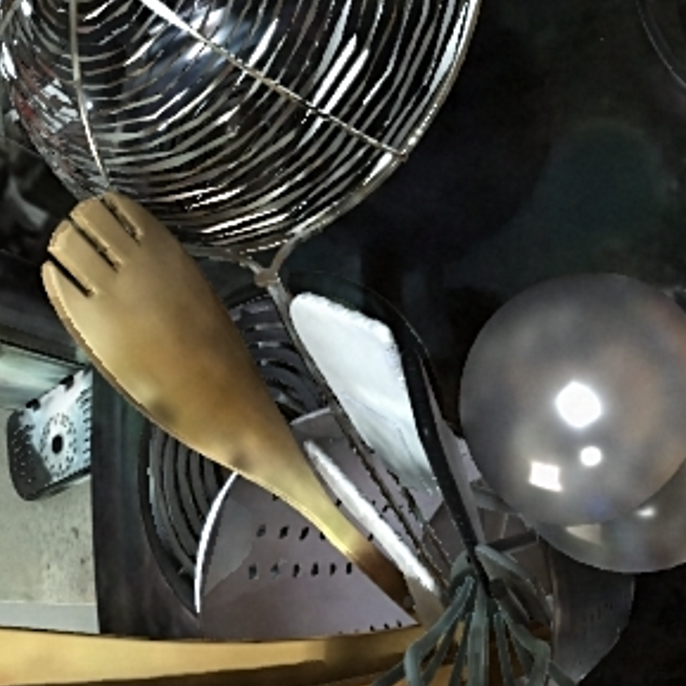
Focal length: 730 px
How far from the ladle located at column 559, row 376 is the wire skimmer located at column 364, row 188 in cm?

The distance of the wire skimmer located at column 364, row 188 from the ladle located at column 559, row 376 is about 6.7 cm.

How far from the spot at column 661, row 162 is the wooden utensil located at column 138, row 321 in cm?

The distance of the wooden utensil located at column 138, row 321 from the spot at column 661, row 162 is about 31.1 cm.

How far from the spot at column 585, row 409 is the spot at column 312, row 504 in cm?

The distance of the spot at column 312, row 504 from the spot at column 585, row 409 is about 12.1 cm.

How far from the spot at column 570, row 611 is the spot at column 129, row 267 in cm?

The distance of the spot at column 129, row 267 from the spot at column 570, row 611 is about 15.0 cm.

